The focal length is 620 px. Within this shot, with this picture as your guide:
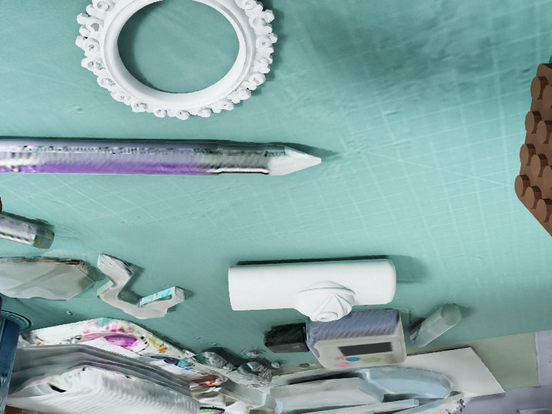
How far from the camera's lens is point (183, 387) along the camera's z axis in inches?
15.01

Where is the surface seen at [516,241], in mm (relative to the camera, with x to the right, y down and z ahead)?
(94, 14, 240)

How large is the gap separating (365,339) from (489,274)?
0.068 metres

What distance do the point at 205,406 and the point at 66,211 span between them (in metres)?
0.247

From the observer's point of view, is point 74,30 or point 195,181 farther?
point 195,181

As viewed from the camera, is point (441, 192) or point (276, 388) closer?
point (441, 192)

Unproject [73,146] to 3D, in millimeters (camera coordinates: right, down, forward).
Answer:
(-54, -16, 166)

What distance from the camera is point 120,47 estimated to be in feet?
0.460

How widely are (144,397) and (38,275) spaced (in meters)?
0.114

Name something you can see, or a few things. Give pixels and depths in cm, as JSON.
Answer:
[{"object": "grey-white scrap", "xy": [116, 267], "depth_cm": 23.9}]

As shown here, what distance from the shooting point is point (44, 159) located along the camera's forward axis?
0.164 m

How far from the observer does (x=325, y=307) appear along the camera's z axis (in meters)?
0.237

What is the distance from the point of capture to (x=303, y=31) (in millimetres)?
138

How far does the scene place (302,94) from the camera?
15.7 cm

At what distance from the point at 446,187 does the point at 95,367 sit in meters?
0.204

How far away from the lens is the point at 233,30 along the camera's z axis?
137mm

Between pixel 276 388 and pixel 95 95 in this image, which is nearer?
pixel 95 95

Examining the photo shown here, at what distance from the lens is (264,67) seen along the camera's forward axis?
0.475ft
